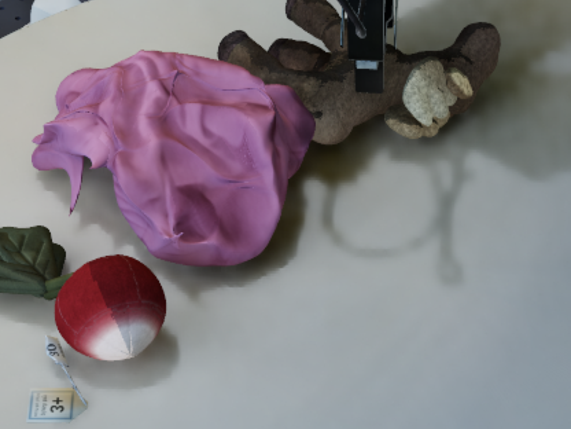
sensor-to-spot at (246, 84) distance (metres) = 1.98
Distance (the spot at (36, 106), the pink cloth at (146, 127)) (metres) = 0.19
the pink cloth at (146, 127) distance to camera (metres) = 1.93
measured depth of the spot at (365, 230) (metres) = 1.96
